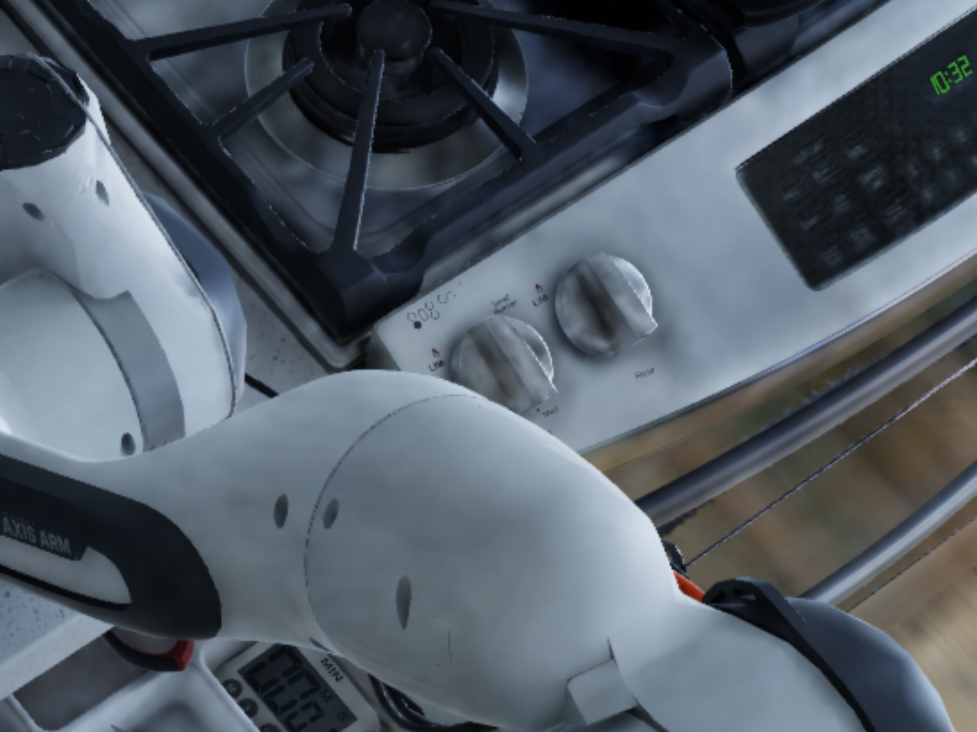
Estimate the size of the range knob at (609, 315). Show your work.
True size ≈ 5.4 cm
Endpoints: (581, 259), (626, 350)
Apparent size = √((626 − 581)² + (350 − 259)²) = 102 px
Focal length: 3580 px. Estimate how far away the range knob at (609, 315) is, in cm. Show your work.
Depth = focal length × true size ÷ apparent size = 3580 × 5.4 ÷ 102 = 189.5 cm
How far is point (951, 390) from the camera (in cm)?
243.0
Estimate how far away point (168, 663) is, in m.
1.88
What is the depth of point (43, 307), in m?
1.48
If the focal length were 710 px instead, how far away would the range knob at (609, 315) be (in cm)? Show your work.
Depth = focal length × true size ÷ apparent size = 710 × 5.4 ÷ 102 = 37.6 cm
